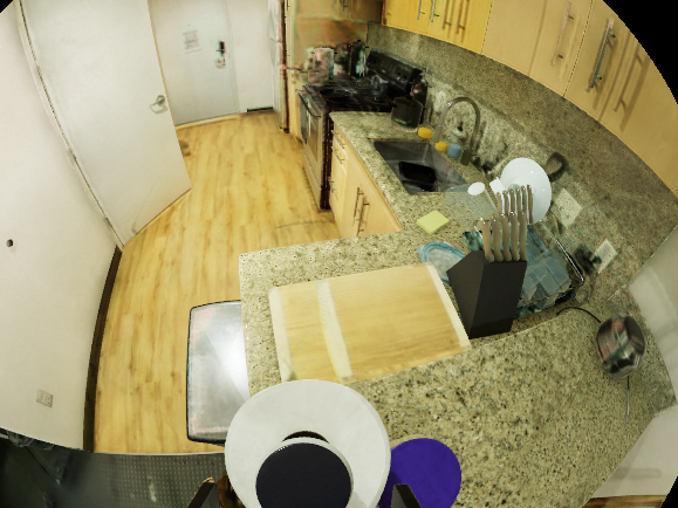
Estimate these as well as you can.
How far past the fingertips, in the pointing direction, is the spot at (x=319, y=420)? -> 90 mm
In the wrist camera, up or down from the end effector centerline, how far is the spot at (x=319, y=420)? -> Up 8 mm
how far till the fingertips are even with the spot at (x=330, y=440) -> 82 mm
